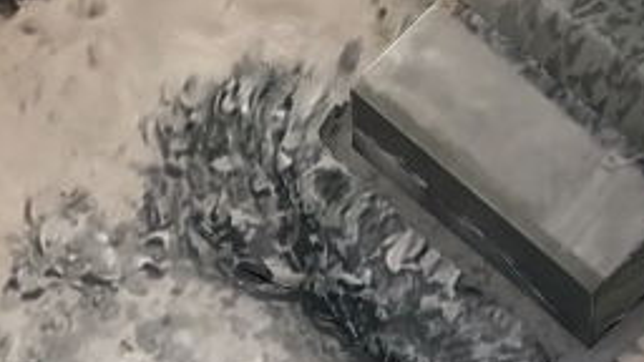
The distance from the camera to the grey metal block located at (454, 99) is 246 cm.
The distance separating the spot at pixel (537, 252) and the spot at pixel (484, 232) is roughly 5 cm.
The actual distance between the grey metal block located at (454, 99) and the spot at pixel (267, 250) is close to 15 cm.
